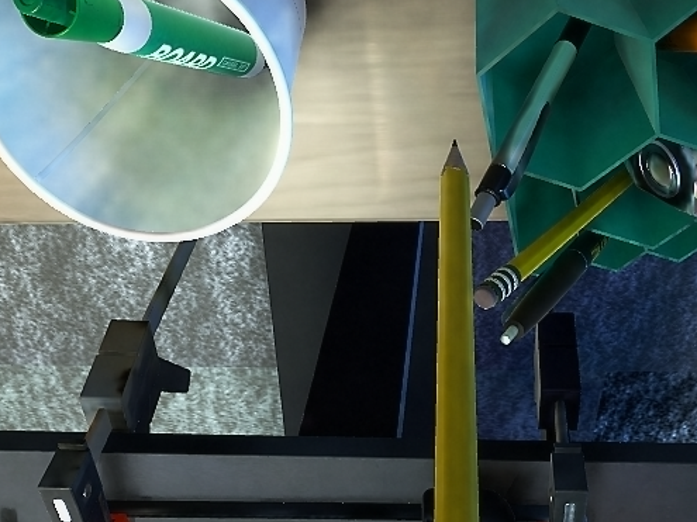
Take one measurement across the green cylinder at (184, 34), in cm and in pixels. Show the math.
Physical size ≈ 1.7 cm
Edge pixels: (177, 64), (190, 14)
Apparent size = √((190 − 177)² + (64 − 14)²) = 52 px
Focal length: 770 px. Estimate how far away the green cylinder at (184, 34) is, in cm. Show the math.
Distance from the camera = focal length × physical size ÷ apparent size = 770 × 1.7 ÷ 52 = 25.2 cm
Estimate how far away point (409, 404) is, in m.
1.39
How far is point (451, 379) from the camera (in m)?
0.14
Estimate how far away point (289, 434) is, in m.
1.44
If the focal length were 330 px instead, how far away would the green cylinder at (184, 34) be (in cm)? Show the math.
Distance from the camera = focal length × physical size ÷ apparent size = 330 × 1.7 ÷ 52 = 10.8 cm
